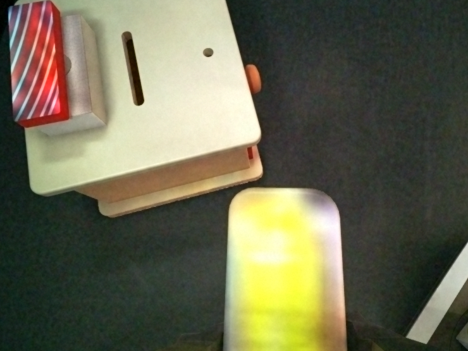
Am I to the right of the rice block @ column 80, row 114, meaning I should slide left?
Yes
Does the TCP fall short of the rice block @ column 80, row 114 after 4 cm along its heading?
Yes
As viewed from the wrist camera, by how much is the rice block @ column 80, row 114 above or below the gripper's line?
Up: 7.5 cm
